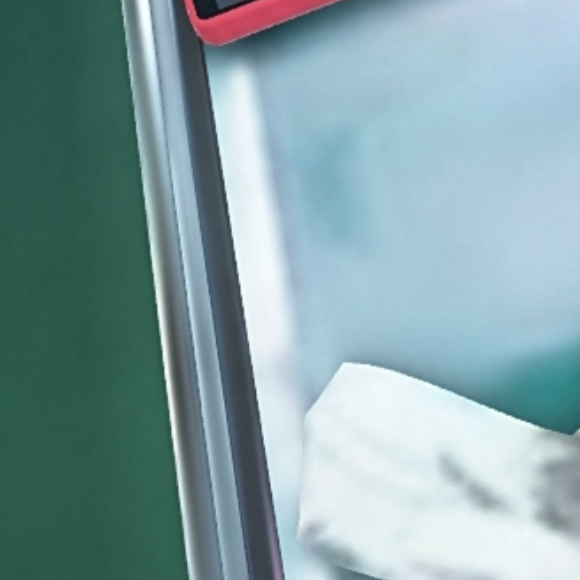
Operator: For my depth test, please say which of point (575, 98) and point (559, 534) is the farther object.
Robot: Point (575, 98).
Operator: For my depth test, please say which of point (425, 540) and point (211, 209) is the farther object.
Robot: Point (211, 209).
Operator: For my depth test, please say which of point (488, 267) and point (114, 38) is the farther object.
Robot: Point (114, 38).
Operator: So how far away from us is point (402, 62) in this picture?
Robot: 23.8 inches.
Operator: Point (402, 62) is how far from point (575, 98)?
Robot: 3.0 inches.
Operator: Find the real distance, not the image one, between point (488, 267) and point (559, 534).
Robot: 4.5 inches.
